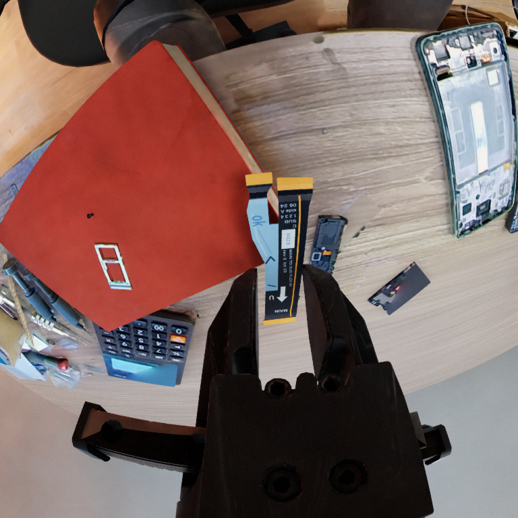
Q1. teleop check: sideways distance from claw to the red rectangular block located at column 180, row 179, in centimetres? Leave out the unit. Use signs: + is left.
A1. 4.4

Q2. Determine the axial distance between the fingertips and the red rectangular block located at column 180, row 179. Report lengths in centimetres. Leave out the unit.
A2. 1.1

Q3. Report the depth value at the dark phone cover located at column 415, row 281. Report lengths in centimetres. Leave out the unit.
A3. 21.3

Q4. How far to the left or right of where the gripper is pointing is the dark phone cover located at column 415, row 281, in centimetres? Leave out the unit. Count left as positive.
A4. -13.8

